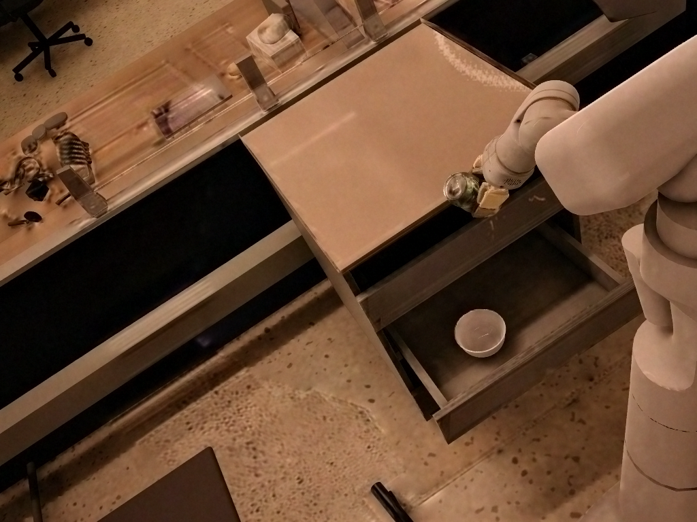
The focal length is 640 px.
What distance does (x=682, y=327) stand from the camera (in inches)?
29.34

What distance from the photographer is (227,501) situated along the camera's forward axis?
1.190m

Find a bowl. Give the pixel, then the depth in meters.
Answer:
(483, 334), 1.643 meters

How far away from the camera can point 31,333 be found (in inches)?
78.50

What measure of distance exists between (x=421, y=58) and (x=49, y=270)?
1.238 meters

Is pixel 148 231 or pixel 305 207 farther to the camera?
pixel 148 231

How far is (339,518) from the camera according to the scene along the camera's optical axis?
6.233ft

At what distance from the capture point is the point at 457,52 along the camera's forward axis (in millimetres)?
1680

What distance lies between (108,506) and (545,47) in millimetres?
2224

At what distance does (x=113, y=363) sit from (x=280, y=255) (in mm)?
629

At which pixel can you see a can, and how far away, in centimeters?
[461, 193], 120.0 centimeters

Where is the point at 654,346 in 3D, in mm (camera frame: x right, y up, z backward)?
(409, -114, -850)

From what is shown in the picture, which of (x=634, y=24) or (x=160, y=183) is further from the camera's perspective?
(x=634, y=24)

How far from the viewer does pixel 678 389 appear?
0.809 m

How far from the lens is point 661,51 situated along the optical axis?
2606 millimetres

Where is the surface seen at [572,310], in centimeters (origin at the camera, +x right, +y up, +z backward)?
(56.8, -12.5, -161.0)

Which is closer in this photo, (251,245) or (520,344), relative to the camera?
(520,344)

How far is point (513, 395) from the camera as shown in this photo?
1.535 metres

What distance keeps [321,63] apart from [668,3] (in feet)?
3.392
